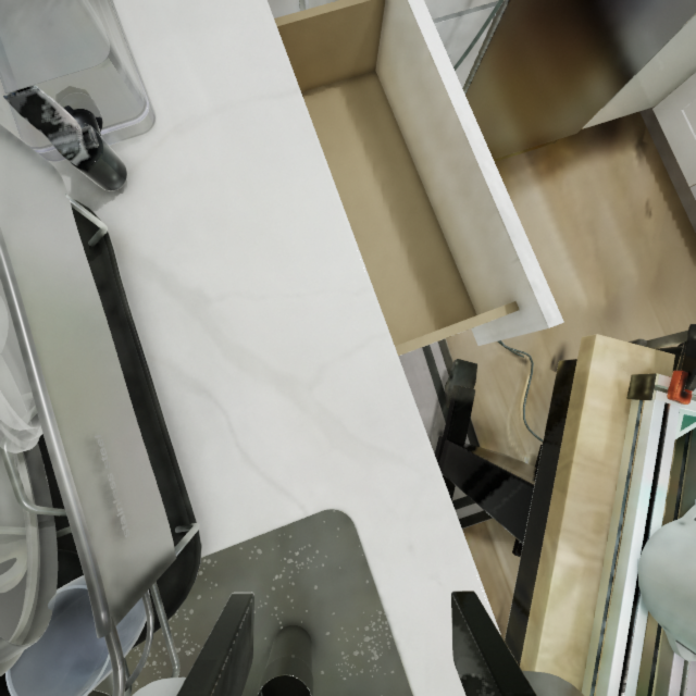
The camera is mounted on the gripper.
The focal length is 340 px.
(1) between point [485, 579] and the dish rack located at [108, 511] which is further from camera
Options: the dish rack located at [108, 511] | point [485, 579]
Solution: point [485, 579]
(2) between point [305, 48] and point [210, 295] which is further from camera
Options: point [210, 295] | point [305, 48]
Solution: point [305, 48]
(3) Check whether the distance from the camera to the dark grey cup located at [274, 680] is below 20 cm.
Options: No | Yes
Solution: No
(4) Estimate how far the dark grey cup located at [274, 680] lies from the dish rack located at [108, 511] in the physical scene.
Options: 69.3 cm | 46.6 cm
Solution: 46.6 cm
